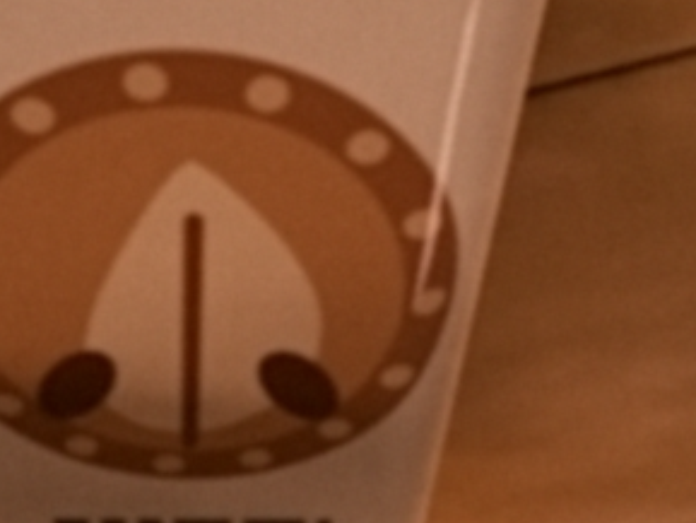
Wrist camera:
Tell me how far into the scene point 364,302 sits, measured from the camera.
a: 2.5 inches b: 5.9 inches c: 3.8 inches
Answer: c: 3.8 inches
Point 629,215 nearer to the lens than point 99,244?
a: No b: Yes
Answer: a: No
Report the depth value at point 398,384.
a: 2.4 inches b: 7.3 inches c: 4.2 inches
Answer: c: 4.2 inches
Which is more close to camera, point 388,167 or point 208,509?
a: point 388,167 b: point 208,509
Answer: a: point 388,167
I need to know: is point 51,316 over 2 inches from the camera?
a: Yes b: No
Answer: a: Yes
